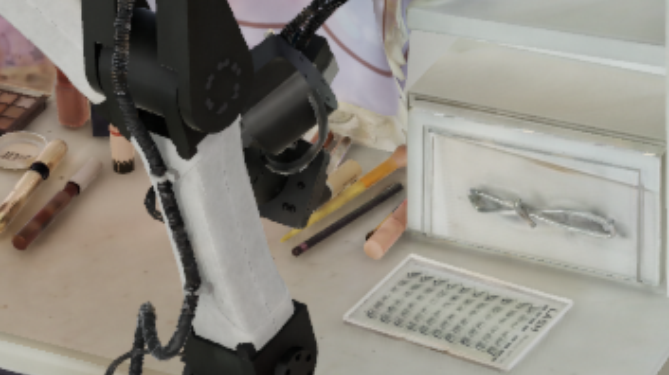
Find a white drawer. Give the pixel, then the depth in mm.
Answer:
(586, 228), 2526 mm

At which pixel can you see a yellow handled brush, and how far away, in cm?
(359, 186), 265.9 cm

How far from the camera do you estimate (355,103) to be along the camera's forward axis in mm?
2712

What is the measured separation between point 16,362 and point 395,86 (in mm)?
400

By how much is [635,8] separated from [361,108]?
32.7 centimetres

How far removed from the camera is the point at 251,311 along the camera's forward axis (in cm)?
219.2

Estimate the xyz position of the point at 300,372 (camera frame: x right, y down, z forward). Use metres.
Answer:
(-0.023, 0.127, 2.235)

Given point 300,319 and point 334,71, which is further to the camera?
point 334,71

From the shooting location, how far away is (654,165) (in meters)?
2.47

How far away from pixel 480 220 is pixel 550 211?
8.0cm

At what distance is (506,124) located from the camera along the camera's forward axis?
2.52 m

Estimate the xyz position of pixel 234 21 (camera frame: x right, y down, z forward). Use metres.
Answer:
(-0.063, -0.105, 2.048)

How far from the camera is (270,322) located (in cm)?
220.7

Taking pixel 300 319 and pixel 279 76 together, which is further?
pixel 279 76

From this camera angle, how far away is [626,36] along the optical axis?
243.6 centimetres

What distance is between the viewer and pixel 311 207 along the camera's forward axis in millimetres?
2511

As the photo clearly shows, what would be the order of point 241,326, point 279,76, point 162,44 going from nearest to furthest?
point 162,44
point 241,326
point 279,76

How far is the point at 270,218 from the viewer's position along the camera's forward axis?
8.244 ft

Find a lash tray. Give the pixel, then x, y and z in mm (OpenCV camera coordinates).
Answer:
[414,315], at (61, 98, 2497)

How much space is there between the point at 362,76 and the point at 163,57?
2.186 feet
